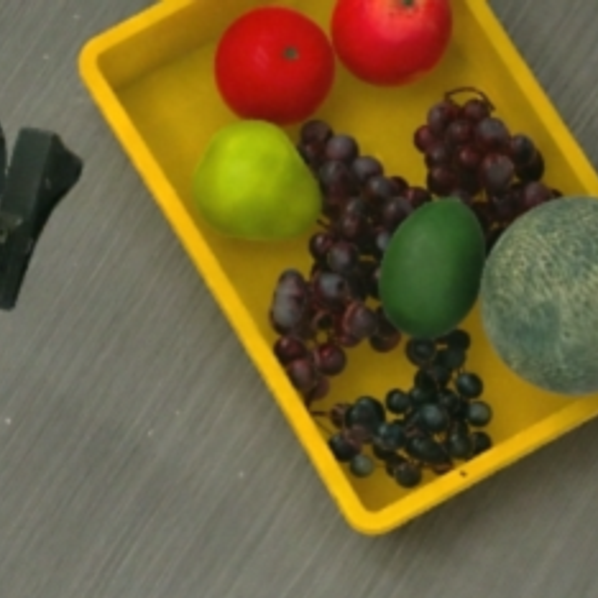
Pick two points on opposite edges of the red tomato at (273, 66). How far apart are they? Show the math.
True size ≈ 7.6 cm
Endpoints: (215, 66), (334, 66)
Size in pixels = 334 − 215 = 119 px
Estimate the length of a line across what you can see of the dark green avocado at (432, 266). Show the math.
True size ≈ 8.8 cm
Endpoints: (418, 339), (446, 199)
Size in pixels = √((446 − 418)² + (339 − 199)²) = 143 px
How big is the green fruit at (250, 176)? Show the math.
True size ≈ 7.8 cm
Endpoints: (233, 123), (270, 240)
Size in pixels = √((270 − 233)² + (240 − 123)²) = 123 px
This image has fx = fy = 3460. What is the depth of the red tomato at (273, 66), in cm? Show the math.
Depth = focal length × true size ÷ size in pixels = 3460 × 7.6 ÷ 119 = 221.0 cm
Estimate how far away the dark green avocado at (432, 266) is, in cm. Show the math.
Depth = focal length × true size ÷ size in pixels = 3460 × 8.8 ÷ 143 = 212.9 cm
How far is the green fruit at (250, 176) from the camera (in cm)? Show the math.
Depth = focal length × true size ÷ size in pixels = 3460 × 7.8 ÷ 123 = 219.4 cm
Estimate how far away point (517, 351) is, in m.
2.111
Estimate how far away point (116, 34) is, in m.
2.226
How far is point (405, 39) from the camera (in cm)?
220.5
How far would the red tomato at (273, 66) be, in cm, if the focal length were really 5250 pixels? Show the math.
Depth = focal length × true size ÷ size in pixels = 5250 × 7.6 ÷ 119 = 335.3 cm
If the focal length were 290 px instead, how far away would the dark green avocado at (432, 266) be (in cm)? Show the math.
Depth = focal length × true size ÷ size in pixels = 290 × 8.8 ÷ 143 = 17.8 cm
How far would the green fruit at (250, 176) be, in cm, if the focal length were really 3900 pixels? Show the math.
Depth = focal length × true size ÷ size in pixels = 3900 × 7.8 ÷ 123 = 247.3 cm
